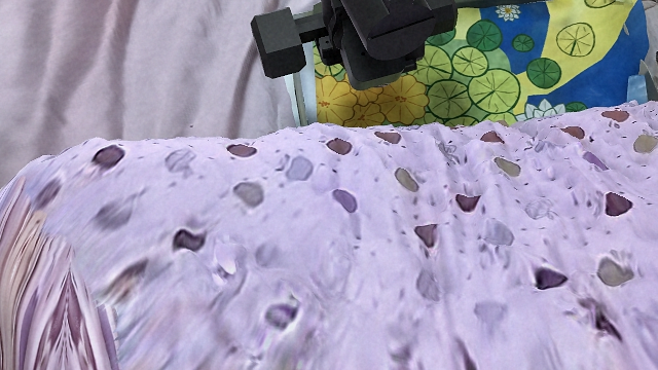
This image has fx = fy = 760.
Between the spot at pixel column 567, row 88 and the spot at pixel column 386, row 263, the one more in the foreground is the spot at pixel column 386, row 263.
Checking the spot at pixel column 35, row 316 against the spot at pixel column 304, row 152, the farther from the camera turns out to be the spot at pixel column 304, row 152.
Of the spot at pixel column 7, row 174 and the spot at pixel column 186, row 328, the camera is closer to the spot at pixel column 186, row 328.
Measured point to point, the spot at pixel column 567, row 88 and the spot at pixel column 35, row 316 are fifty-nine centimetres apart.
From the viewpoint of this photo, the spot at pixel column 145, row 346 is forty-four centimetres away.
